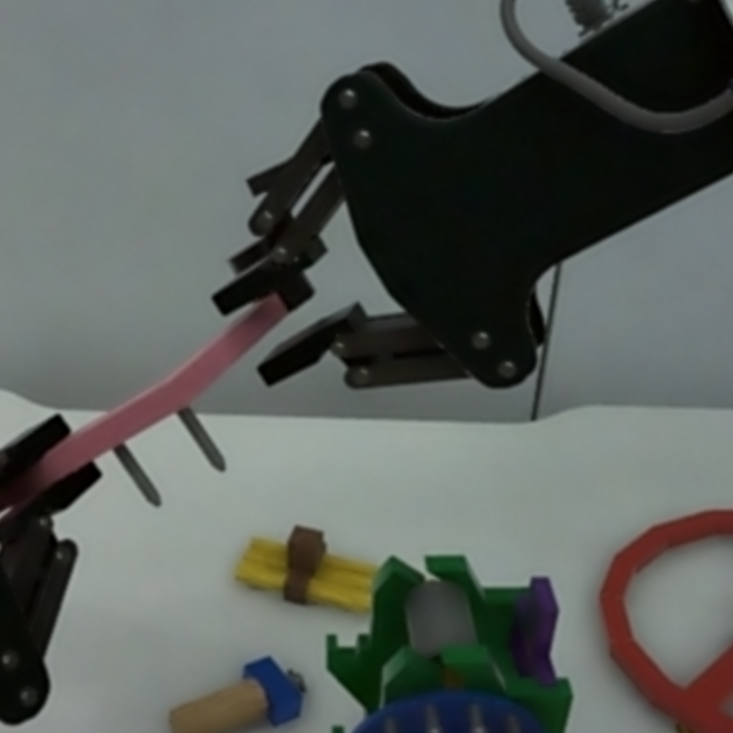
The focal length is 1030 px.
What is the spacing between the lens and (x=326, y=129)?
10.38 inches

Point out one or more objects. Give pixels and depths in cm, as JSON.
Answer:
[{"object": "lever", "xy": [120, 422], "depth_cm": 27.3}, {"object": "sheaf", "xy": [310, 580], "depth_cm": 53.8}]

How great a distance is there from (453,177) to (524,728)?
0.598ft

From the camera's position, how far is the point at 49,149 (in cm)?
61.5

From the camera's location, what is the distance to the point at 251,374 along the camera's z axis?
0.699 meters

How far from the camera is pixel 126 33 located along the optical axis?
580mm

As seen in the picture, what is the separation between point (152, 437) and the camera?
2.154ft

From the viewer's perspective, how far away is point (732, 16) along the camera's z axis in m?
0.221

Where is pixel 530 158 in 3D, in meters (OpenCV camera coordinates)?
(0.038, -0.049, 0.254)

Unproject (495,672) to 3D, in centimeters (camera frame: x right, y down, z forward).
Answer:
(4.1, 9.7, 32.6)

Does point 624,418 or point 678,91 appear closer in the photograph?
point 678,91

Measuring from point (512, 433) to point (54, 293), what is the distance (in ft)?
1.031

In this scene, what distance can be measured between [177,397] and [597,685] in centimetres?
32.0

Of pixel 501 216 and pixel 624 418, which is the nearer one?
pixel 501 216

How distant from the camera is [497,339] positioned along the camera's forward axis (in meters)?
0.273

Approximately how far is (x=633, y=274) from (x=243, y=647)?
336mm

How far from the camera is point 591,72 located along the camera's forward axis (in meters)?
0.244

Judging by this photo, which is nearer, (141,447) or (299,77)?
(299,77)
